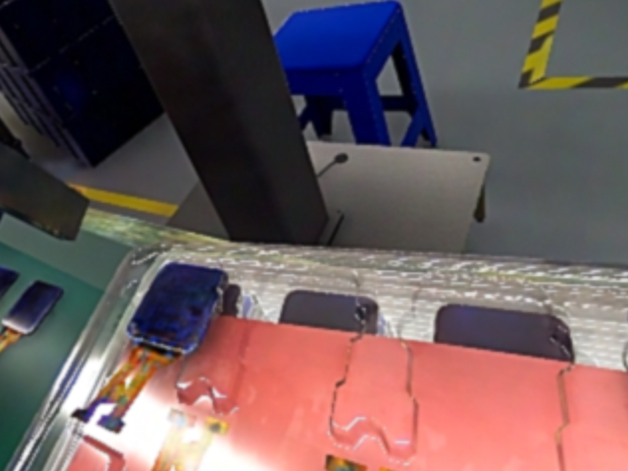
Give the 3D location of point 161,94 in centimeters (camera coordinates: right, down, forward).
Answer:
(-22.1, -20.4, 61.6)

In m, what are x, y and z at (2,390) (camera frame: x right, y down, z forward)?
(-0.188, 0.093, 0.257)

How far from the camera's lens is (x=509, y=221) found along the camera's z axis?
122.8 centimetres

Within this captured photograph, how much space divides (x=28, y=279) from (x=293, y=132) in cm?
49.6

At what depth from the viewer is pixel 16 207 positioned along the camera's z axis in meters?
0.148

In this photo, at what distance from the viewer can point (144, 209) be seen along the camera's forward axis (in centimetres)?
150.7

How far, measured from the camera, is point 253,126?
0.632 meters

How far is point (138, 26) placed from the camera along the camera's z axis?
1.740ft

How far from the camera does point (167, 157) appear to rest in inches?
66.10

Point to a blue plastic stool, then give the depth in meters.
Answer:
(344,58), 0.985 meters

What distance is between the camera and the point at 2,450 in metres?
0.234

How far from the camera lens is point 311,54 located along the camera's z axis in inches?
40.55
